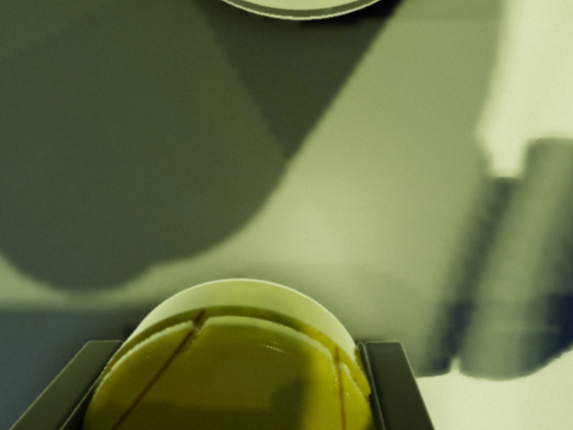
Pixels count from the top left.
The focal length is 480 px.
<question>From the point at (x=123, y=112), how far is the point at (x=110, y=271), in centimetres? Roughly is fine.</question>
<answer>3 centimeters</answer>
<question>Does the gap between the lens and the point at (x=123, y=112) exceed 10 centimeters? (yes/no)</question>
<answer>no</answer>
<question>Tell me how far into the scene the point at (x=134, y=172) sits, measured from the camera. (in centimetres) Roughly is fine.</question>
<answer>8 centimeters</answer>
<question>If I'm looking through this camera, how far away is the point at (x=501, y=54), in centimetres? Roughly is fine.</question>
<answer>7 centimeters</answer>
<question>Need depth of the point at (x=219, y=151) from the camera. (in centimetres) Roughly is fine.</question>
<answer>8 centimeters</answer>
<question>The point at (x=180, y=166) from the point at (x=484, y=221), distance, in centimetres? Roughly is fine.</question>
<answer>5 centimeters</answer>
